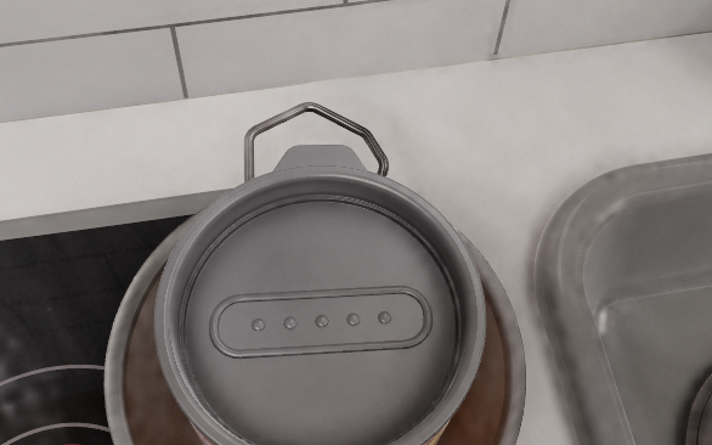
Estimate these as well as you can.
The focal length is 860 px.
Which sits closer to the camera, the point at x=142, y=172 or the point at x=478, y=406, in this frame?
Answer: The point at x=478, y=406
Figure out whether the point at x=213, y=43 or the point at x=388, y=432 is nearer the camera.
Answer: The point at x=388, y=432
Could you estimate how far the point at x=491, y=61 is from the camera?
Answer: 284 mm
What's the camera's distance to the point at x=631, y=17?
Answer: 276 mm
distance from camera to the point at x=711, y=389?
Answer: 298 mm
